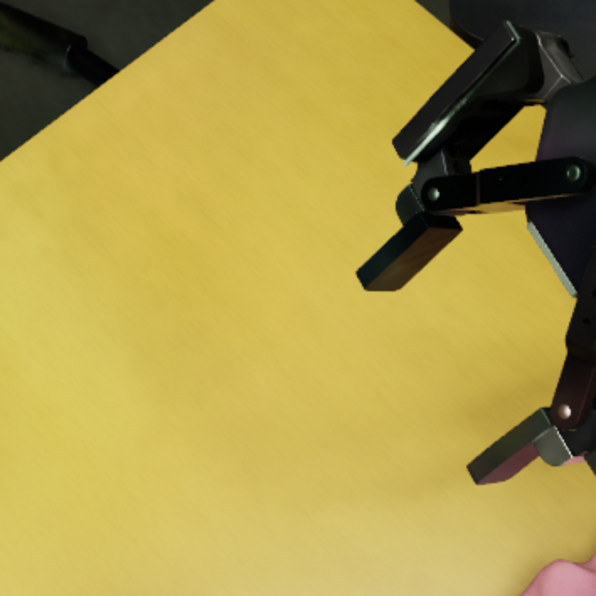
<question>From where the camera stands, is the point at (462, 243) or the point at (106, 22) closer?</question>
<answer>the point at (462, 243)</answer>
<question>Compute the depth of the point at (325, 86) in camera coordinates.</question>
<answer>79.6 centimetres</answer>
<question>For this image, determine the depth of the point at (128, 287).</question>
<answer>75.0 centimetres</answer>
